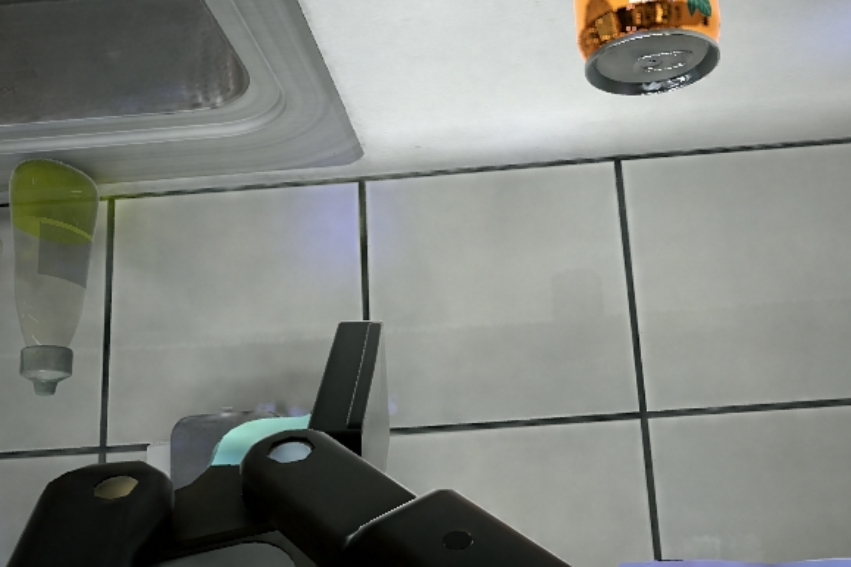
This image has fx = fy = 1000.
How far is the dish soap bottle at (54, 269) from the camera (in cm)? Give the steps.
Physical size ≈ 13.0 cm
Opposite edges: (54, 160), (54, 345)
Size in the image = 345 - 160 = 185 px
Depth = focal length × physical size / size in the image = 1000 × 13.0 / 185 = 70.3 cm
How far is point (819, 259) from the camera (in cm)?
75.4
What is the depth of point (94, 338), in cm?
77.5
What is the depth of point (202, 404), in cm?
75.7
